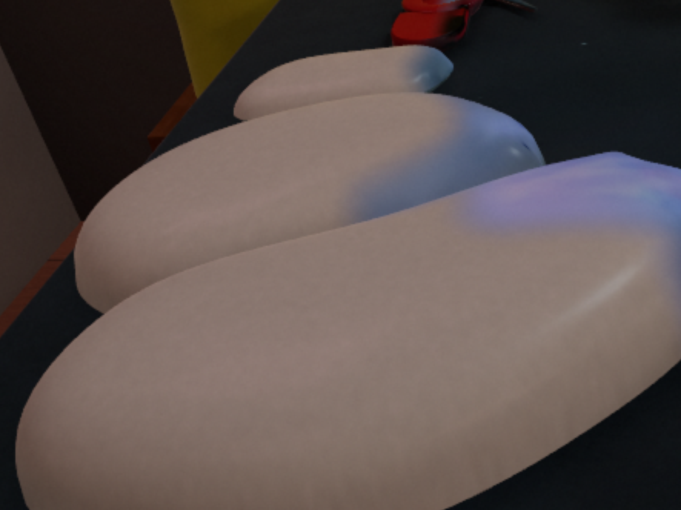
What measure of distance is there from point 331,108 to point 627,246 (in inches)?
7.93

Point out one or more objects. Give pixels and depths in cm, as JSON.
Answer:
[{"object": "red tape dispenser", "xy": [446, 20], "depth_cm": 61.6}, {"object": "white plastic pack", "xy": [288, 430], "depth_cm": 27.8}]

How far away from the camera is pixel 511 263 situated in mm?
313

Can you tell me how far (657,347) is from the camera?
0.997ft

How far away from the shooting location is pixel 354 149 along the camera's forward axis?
16.49 inches

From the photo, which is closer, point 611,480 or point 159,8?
point 611,480

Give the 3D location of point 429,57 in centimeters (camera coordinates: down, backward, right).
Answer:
(-12.7, -54.3, 5.7)

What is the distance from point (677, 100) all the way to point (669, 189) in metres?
0.175

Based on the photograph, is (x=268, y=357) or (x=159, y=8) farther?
(x=159, y=8)

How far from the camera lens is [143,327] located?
1.075ft

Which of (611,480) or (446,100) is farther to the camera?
(446,100)

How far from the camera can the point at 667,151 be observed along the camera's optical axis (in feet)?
1.463

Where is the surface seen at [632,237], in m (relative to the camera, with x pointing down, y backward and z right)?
(-0.007, -0.316, 0.110)

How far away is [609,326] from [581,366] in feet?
0.059

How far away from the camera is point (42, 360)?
0.414m

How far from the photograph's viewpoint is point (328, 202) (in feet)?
1.308

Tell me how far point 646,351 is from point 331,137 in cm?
19.7

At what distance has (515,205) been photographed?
34.2 cm
